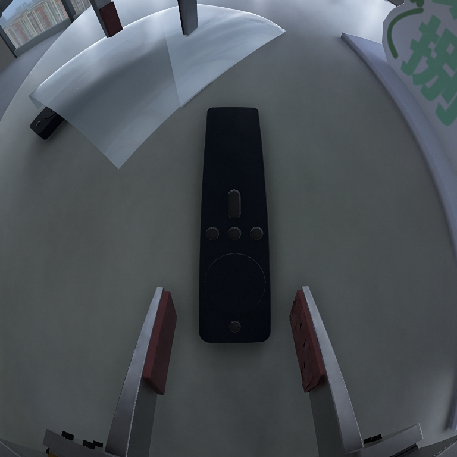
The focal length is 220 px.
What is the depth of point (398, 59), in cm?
15.9
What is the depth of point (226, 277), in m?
0.110
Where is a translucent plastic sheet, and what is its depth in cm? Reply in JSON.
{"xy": [127, 72], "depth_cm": 12.6}
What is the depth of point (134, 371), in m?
0.061
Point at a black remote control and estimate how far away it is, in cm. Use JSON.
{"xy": [246, 307], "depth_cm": 10.6}
